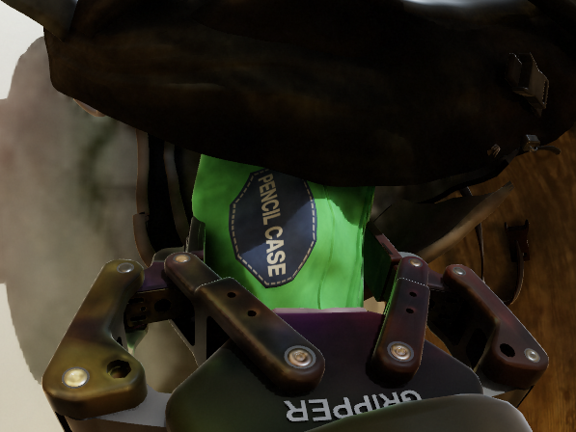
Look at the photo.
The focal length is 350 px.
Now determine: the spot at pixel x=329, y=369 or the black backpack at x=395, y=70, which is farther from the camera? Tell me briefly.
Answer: Looks like the black backpack at x=395, y=70.
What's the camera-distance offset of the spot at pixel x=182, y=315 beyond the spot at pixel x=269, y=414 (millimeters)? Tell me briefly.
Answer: By about 50 millimeters.
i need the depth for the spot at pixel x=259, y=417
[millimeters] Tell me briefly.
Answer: Roughly 63 millimeters.
